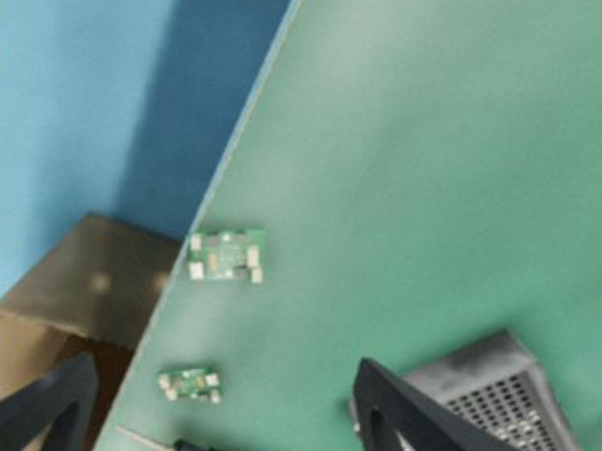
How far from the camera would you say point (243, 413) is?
196 millimetres

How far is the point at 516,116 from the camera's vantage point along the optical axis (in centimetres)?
15.6

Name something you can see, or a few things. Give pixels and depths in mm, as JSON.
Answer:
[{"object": "green circuit board", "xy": [207, 260], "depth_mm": 150}]

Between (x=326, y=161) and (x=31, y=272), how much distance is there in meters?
0.645

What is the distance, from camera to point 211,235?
0.144 meters

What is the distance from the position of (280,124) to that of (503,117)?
77 mm

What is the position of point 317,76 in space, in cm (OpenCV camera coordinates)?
(0.1, -4.7, 13.7)

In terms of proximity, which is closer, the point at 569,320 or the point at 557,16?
the point at 557,16

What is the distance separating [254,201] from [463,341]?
0.420 feet

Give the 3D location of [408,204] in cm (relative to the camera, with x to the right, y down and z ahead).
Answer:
(3.8, -0.5, 16.2)

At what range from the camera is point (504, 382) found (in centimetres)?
19.2

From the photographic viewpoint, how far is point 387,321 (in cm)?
18.4

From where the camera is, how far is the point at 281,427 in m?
0.205

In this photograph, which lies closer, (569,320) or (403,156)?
(403,156)

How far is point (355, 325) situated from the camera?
182mm

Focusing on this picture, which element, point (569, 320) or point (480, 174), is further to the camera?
point (569, 320)

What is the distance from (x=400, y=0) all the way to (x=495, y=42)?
34 mm

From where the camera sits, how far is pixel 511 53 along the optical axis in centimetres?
14.7
